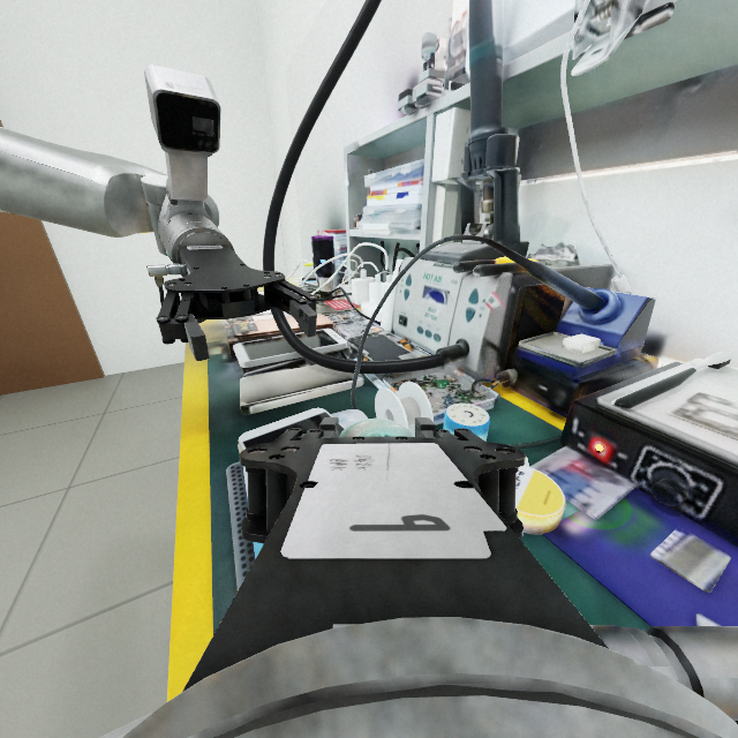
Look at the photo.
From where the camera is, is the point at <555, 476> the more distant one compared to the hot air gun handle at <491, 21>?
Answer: no
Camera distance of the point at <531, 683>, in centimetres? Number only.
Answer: 1.5
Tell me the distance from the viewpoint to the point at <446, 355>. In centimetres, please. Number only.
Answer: 36.8
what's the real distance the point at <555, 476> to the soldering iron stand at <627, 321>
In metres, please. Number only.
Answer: 0.203
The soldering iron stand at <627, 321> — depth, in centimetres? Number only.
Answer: 32.7
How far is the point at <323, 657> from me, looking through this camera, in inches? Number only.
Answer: 0.7
